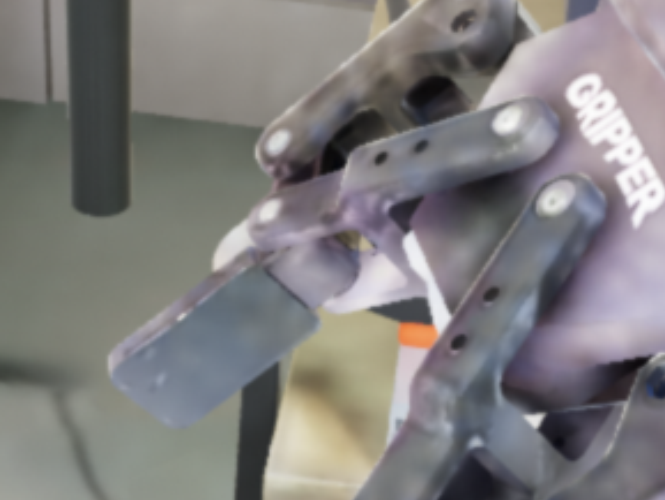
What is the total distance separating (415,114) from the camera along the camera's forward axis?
32.3 centimetres

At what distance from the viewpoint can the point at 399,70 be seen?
1.009ft

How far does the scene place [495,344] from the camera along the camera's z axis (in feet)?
0.772

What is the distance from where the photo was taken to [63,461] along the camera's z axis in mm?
1789

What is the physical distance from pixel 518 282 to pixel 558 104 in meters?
0.044

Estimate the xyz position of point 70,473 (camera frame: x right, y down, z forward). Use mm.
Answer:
(-287, 245, 1774)

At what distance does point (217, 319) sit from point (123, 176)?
0.475 m

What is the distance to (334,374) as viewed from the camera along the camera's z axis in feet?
2.534

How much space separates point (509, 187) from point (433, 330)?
1.522 feet

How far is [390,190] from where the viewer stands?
27.8cm

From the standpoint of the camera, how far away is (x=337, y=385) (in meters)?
0.765

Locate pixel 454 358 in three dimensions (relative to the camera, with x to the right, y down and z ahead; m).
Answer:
(0.018, 0.016, 0.237)

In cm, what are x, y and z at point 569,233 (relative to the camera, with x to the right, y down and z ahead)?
(3.6, -0.2, 24.0)

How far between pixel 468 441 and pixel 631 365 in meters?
0.029

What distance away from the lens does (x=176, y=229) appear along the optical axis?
2186 mm

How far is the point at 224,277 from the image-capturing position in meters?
0.302
